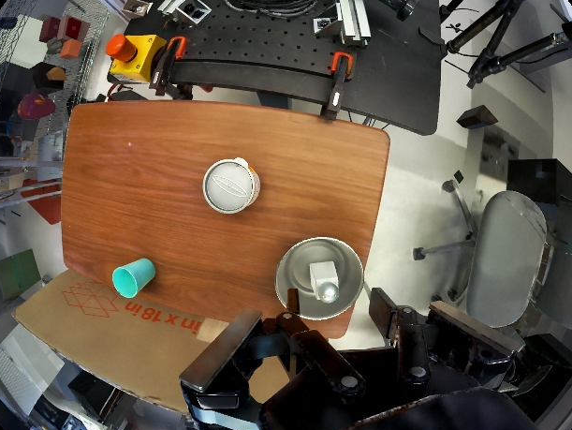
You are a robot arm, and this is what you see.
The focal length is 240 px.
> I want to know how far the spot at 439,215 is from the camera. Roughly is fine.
114 cm
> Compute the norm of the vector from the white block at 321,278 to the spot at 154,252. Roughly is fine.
27 cm
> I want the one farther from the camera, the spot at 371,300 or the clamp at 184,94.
the clamp at 184,94
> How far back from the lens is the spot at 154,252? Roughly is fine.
36 cm
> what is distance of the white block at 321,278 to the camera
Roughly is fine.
30 cm
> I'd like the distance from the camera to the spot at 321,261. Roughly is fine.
35 cm
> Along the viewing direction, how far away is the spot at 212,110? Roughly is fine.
33 cm
